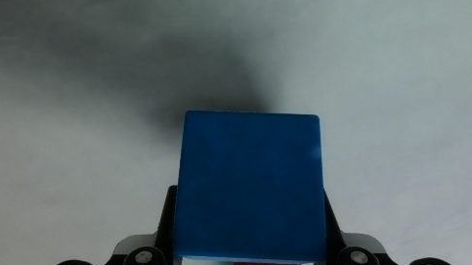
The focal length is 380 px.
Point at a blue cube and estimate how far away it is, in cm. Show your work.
Position in the image: (225, 180)
Opposite edges: (249, 261), (254, 112)
Span in the image = √((254 − 249)² + (261 − 112)²) = 149 px
Real span ≈ 5.0 cm
Distance from the camera = focal length × real span ÷ span in the image = 380 × 5.0 ÷ 149 = 12.8 cm
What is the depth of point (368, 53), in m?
0.172
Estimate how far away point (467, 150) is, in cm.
22.9
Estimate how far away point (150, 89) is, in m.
0.171
